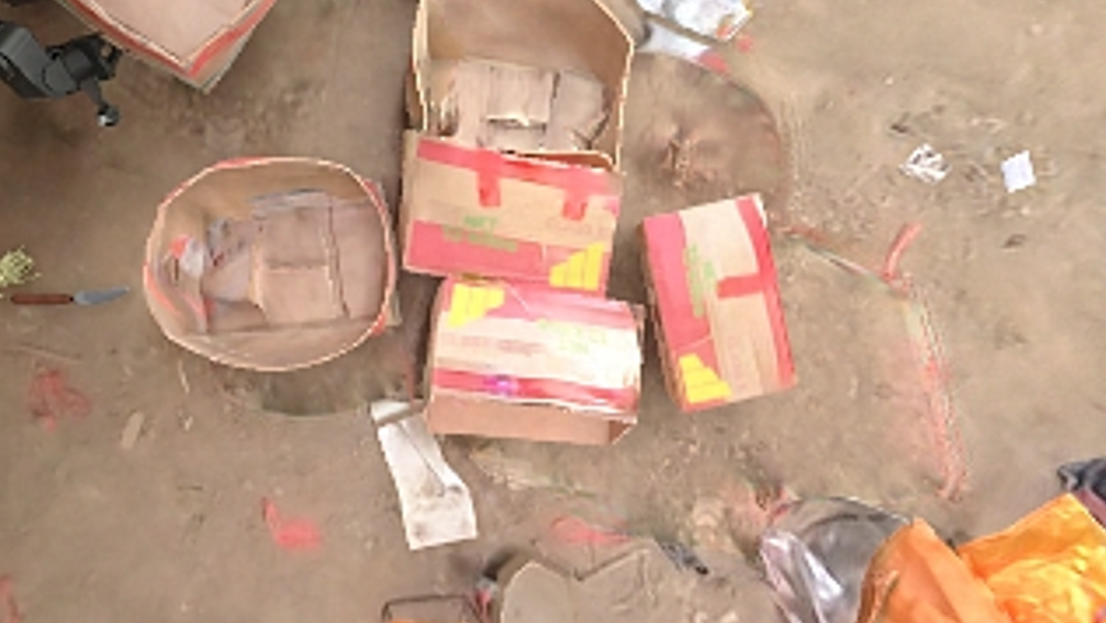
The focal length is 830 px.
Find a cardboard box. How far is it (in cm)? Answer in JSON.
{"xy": [698, 274], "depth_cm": 169.5}
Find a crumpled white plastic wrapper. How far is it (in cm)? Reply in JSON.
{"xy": [726, 12], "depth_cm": 190.9}
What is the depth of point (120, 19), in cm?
147.1
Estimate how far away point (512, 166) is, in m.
1.552
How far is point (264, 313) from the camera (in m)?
1.778
